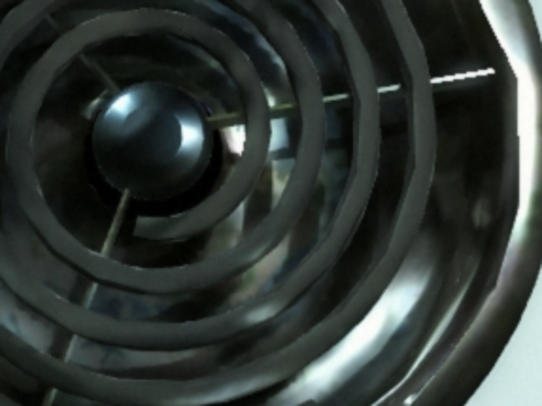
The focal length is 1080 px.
Quick one: depth of the spot at (152, 161)? Report lengths in centimetres.

30.4 cm

Work out how far the spot at (471, 127) is from the camera's viewpoint. Report lengths in centimetres.

33.2 cm

What's the z-distance of the stove coil at (152, 127) from the camera? Report lengths in centimetres.

30.6 cm

